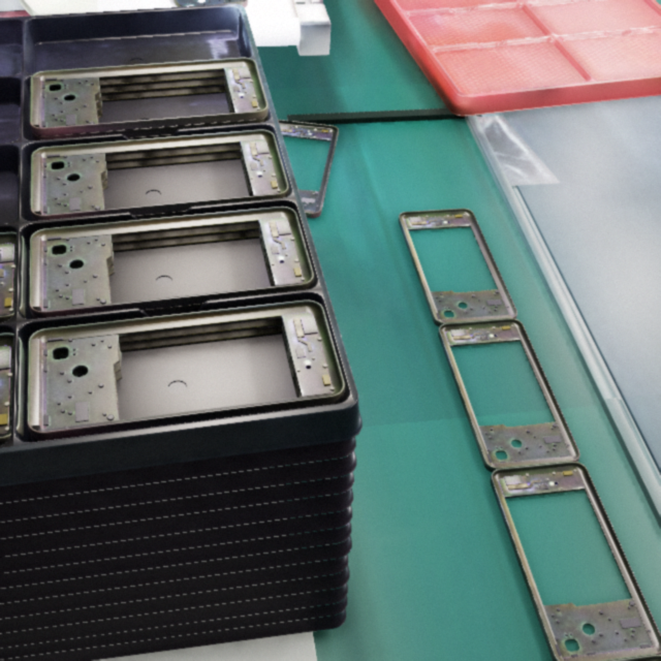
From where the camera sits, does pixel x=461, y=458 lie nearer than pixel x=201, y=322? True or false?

false

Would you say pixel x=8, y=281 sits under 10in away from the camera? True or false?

false

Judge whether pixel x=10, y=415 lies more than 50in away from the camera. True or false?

false

